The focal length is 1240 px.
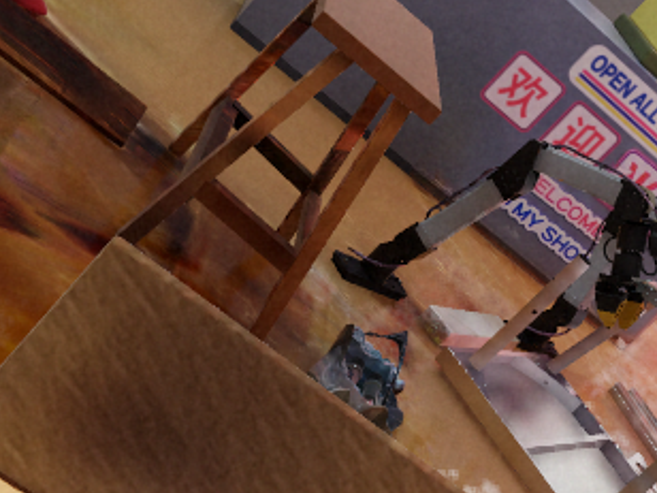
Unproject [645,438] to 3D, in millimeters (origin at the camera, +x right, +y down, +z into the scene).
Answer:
(794, 484, 3081)

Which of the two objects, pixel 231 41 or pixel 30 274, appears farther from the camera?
pixel 231 41

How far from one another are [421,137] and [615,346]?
866mm

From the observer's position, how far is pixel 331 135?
126.64 inches

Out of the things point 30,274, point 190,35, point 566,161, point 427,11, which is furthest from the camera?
point 427,11

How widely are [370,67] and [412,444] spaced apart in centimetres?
70.5

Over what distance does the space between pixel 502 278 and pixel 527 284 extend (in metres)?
0.158

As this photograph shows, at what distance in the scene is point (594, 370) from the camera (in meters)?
3.280

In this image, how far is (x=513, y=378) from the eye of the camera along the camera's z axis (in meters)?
2.739

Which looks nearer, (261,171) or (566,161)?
(566,161)

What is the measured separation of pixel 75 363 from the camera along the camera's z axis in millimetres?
1369

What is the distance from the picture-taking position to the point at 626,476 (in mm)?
2777

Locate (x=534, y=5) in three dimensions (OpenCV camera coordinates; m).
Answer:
(0.540, -0.636, 3.215)

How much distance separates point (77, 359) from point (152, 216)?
635 millimetres

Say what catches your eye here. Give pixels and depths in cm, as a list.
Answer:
- brown wooden stool (367, 24): 196.1 cm
- brown rectangular box (101, 421): 139.6 cm
- dark brown slab (79, 73): 236.2 cm

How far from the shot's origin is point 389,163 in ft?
11.141

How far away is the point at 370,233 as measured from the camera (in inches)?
112.39

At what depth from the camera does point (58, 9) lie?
8.410 ft
